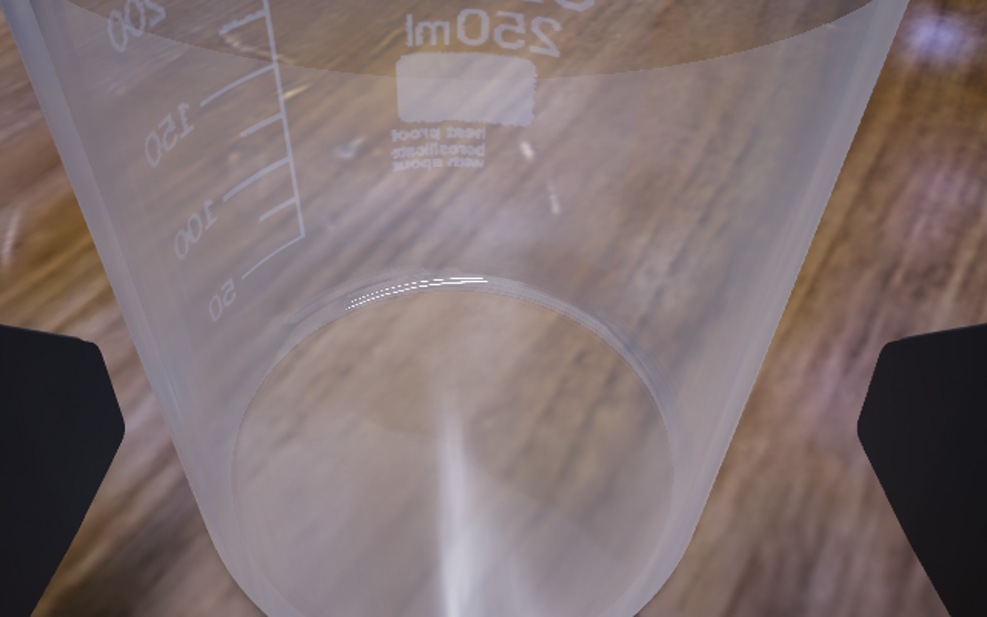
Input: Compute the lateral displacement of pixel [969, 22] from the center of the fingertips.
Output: Right 121 millimeters.
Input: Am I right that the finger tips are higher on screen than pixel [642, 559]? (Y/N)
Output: Y.
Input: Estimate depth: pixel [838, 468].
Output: About 127 millimeters.
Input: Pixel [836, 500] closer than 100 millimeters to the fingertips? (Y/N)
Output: Y.
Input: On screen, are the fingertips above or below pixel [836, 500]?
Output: Above.
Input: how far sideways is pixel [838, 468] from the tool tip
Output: Right 50 millimeters.
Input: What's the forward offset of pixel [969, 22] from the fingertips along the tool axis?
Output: About 156 millimeters.
